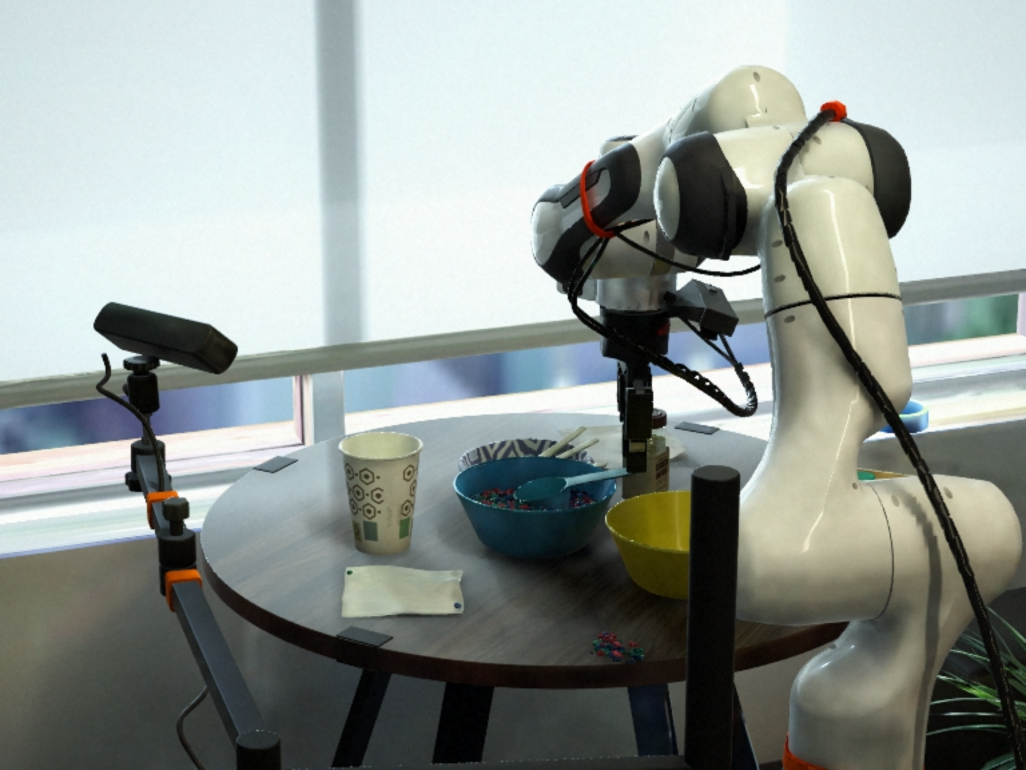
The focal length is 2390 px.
* **true width of the paper cup:** 7 centimetres
* **the paper cup tip-to-tip length:** 14 centimetres
* **camera range to the blue bowl located at (533, 534):** 250 centimetres
* **the white napkin located at (424, 590) distance from the blue scoop located at (543, 493):** 24 centimetres
